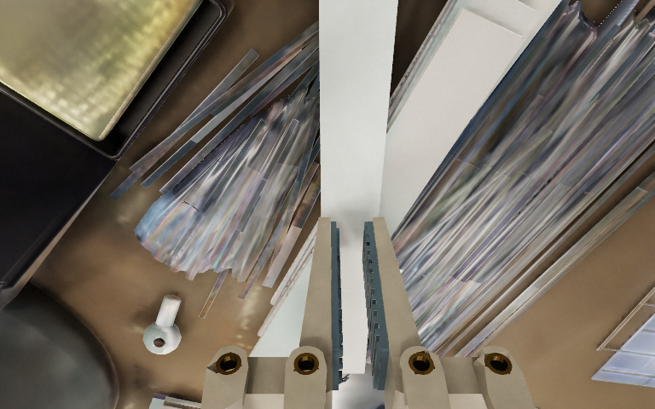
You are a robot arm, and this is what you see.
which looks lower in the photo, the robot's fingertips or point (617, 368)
Point (617, 368)
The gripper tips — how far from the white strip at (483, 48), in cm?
7.7 centimetres
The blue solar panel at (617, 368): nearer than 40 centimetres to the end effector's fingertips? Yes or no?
Yes
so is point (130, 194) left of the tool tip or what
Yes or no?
Yes
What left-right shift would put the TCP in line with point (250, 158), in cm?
3.6 centimetres to the left
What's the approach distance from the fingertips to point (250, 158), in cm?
1.5 centimetres
